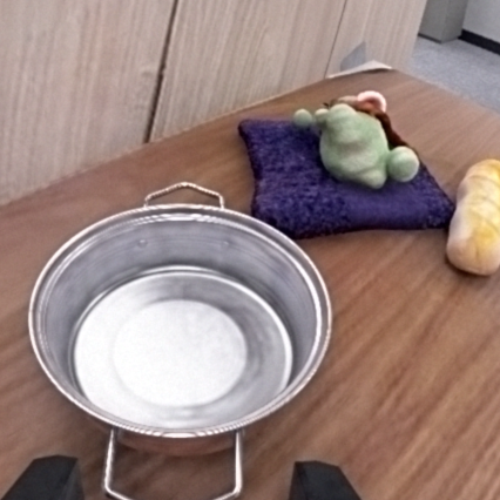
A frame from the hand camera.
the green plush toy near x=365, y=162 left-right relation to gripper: right
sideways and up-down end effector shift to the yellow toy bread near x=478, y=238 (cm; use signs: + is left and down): -12.9, -2.7
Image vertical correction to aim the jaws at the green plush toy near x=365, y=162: up
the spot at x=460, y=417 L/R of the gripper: right
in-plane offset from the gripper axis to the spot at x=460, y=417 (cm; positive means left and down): -9.8, 2.2
